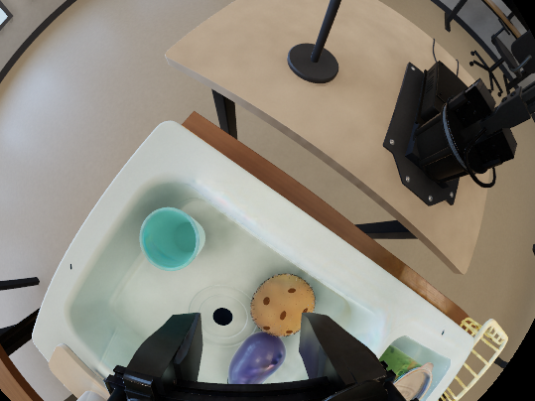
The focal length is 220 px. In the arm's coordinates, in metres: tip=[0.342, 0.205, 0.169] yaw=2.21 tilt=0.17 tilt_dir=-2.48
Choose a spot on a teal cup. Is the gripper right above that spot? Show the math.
Teal cup: pixel (170, 241)
Going straight down, the gripper lands at: (248, 289)
Error right in the picture ≈ -0.066 m
Error up in the picture ≈ 0.042 m
Picture right, in the arm's axes = (cos(yaw), sin(yaw)) = (cos(2.21), sin(2.21)) = (-0.597, 0.803)
Picture up, in the arm's axes = (-sin(yaw), cos(yaw)) = (-0.803, -0.597)
Move = error right * picture right + error up * picture up = -0.066 * (-0.597, 0.803) + 0.042 * (-0.803, -0.597) = (0.006, -0.078) m
Goal = tip + move = (0.342, 0.205) + (0.006, -0.078) = (0.348, 0.127) m
Length of the move = sqrt(0.006^2 + (-0.078)^2) = 0.078 m
Lined up (within 0.02 m)? 0.078 >= 0.02, so no
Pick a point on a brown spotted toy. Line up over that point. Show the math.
Brown spotted toy: pixel (274, 295)
Going straight down, the gripper lands at: (248, 289)
Error right in the picture ≈ 0.019 m
Error up in the picture ≈ 0.002 m
Picture right, in the arm's axes = (cos(yaw), sin(yaw)) = (cos(2.21), sin(2.21)) = (-0.597, 0.803)
Picture up, in the arm's axes = (-sin(yaw), cos(yaw)) = (-0.803, -0.597)
Move = error right * picture right + error up * picture up = 0.019 * (-0.597, 0.803) + 0.002 * (-0.803, -0.597) = (-0.013, 0.014) m
Goal = tip + move = (0.342, 0.205) + (-0.013, 0.014) = (0.329, 0.219) m
Length of the move = sqrt((-0.013)^2 + 0.014^2) = 0.019 m
Lined up before moving (within 0.02 m)? 0.019 < 0.02, so yes
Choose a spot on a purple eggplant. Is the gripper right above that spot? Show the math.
Purple eggplant: pixel (252, 365)
Going straight down, the gripper lands at: (248, 289)
Error right in the picture ≈ 0.003 m
Error up in the picture ≈ -0.055 m
Picture right, in the arm's axes = (cos(yaw), sin(yaw)) = (cos(2.21), sin(2.21)) = (-0.597, 0.803)
Picture up, in the arm's axes = (-sin(yaw), cos(yaw)) = (-0.803, -0.597)
Move = error right * picture right + error up * picture up = 0.003 * (-0.597, 0.803) + (-0.055) * (-0.803, -0.597) = (0.042, 0.035) m
Goal = tip + move = (0.342, 0.205) + (0.042, 0.035) = (0.384, 0.240) m
Length of the move = sqrt(0.042^2 + 0.035^2) = 0.055 m
Lined up (within 0.02 m)? 0.055 >= 0.02, so no
